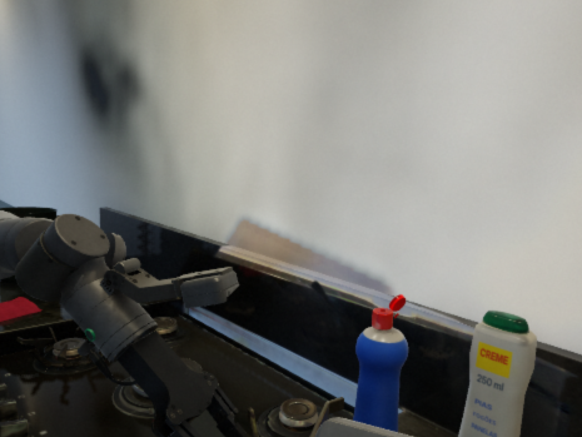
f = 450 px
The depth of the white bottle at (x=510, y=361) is 20.6 inches.
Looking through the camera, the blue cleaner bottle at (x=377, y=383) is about 21.6 inches away.
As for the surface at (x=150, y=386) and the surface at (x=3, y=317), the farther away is the surface at (x=3, y=317).
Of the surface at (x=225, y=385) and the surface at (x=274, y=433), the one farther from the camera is the surface at (x=225, y=385).
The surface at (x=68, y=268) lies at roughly 17.5 inches from the camera.
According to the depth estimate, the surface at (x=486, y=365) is 21.4 inches from the camera.
